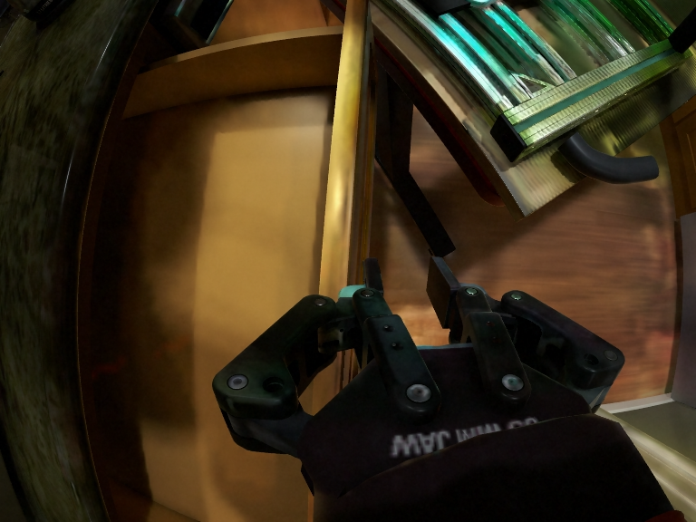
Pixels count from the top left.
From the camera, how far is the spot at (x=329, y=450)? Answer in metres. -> That's 0.063 m.
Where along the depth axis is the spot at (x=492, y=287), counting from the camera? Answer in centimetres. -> Looks like 99.2 cm.
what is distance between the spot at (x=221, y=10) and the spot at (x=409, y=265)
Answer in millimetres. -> ~884 mm
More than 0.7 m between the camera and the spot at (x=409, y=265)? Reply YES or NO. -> YES
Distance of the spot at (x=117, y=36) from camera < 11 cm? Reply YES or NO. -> NO
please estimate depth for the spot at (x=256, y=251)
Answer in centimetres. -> Looks like 32.8 cm.
